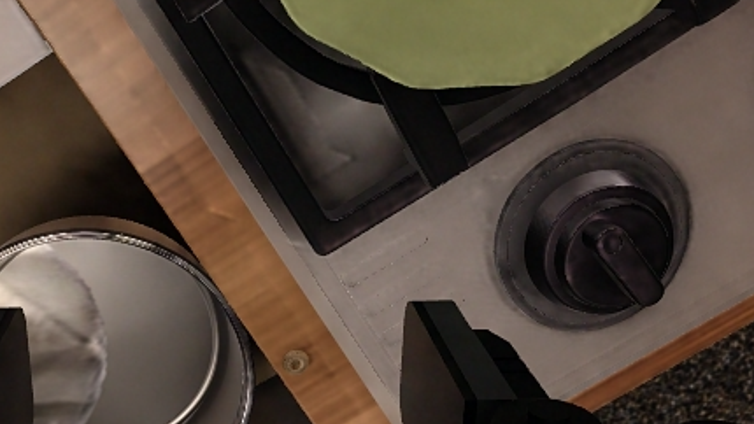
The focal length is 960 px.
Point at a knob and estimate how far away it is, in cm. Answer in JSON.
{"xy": [581, 225], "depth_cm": 22.3}
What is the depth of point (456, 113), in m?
0.225
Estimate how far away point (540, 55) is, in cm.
19.4
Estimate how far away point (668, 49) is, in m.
0.224
